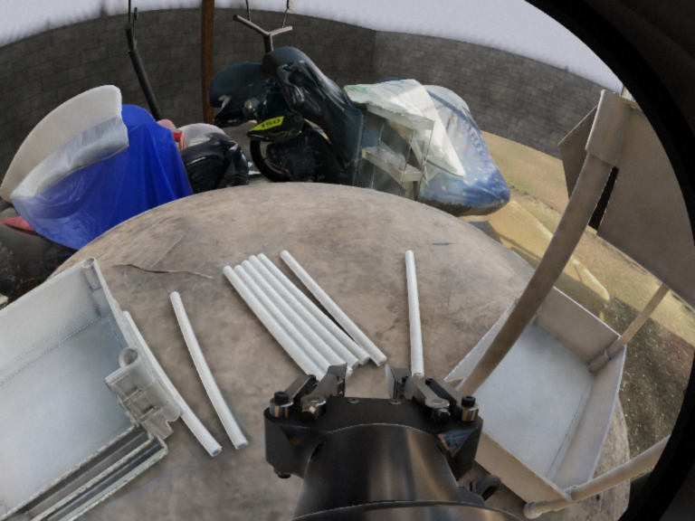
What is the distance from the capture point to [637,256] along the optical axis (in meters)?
0.098

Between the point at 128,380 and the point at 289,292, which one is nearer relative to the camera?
the point at 128,380

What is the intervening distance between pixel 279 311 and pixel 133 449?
0.243 meters

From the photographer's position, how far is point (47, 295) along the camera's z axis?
0.206m

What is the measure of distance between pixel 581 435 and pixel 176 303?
540 mm

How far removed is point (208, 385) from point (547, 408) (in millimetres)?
403

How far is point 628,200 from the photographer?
3.67 inches

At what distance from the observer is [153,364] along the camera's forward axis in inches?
11.19

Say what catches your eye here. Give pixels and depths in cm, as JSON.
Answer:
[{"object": "upright rod", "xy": [578, 492], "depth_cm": 14.2}, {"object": "perforated metal rack", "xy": [403, 175], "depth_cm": 121.8}]

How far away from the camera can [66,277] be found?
22.3 centimetres

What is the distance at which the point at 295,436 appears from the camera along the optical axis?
9.7 centimetres

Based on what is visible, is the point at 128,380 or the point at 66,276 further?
the point at 66,276

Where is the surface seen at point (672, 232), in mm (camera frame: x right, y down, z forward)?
(147, -12, 78)

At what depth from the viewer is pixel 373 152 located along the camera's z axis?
149.6 cm

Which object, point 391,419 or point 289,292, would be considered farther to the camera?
point 289,292

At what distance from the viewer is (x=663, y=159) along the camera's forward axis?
0.234 ft

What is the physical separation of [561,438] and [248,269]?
1.602ft

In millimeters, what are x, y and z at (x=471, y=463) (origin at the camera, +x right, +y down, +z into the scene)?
(53, 87, 101)
